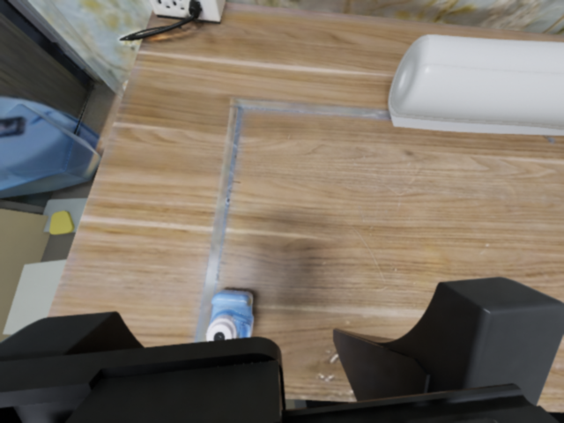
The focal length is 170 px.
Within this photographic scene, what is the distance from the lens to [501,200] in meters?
0.305

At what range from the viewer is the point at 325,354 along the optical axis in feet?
0.792

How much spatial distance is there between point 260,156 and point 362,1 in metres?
0.419

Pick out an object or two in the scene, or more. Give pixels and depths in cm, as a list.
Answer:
- white cylinder [508,70]: 24.6 cm
- white power box [195,11]: 34.0 cm

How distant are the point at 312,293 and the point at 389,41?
1.797 feet

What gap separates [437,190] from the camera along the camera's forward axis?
30.4 centimetres

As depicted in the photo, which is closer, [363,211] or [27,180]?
[363,211]

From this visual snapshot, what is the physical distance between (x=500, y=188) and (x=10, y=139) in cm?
181.2

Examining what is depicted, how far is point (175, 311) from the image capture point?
0.246 m

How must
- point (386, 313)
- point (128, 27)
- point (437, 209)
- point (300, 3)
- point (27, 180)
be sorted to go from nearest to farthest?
point (386, 313)
point (437, 209)
point (300, 3)
point (128, 27)
point (27, 180)

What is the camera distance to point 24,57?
98.4 cm

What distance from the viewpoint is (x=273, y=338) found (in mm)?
243

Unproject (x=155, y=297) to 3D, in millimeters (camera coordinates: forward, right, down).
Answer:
(249, -184, 125)

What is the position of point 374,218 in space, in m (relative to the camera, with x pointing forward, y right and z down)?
(0.288, 0.156, 0.013)

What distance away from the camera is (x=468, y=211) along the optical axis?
0.298m

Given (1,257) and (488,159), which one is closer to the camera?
(488,159)

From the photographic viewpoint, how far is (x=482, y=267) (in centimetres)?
27.7

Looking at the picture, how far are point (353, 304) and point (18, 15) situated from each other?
6.580ft
